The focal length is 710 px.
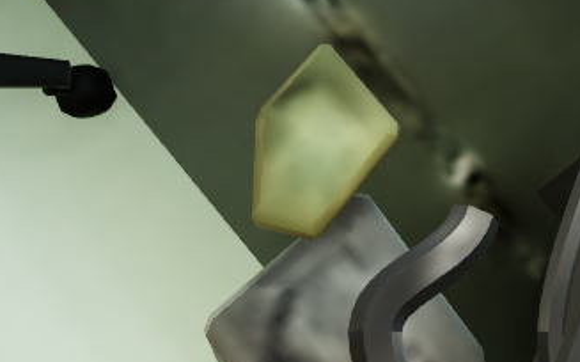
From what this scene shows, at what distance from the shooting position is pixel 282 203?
26.9 cm

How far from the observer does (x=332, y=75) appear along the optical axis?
0.279 m

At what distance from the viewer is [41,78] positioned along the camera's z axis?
740 millimetres

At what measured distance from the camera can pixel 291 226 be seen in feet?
0.889

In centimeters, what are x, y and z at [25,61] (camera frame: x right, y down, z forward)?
(-24.0, -11.1, 74.1)

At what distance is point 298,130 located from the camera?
270 millimetres

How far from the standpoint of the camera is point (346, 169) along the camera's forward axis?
27.0 centimetres

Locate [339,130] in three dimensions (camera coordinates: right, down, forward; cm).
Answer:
(2.0, -1.9, 27.0)

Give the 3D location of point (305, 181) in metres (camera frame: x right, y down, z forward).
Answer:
(0.007, 0.001, 0.267)

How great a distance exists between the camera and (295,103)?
0.275 meters

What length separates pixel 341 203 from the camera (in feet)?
0.895

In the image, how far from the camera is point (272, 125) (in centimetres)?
27.5
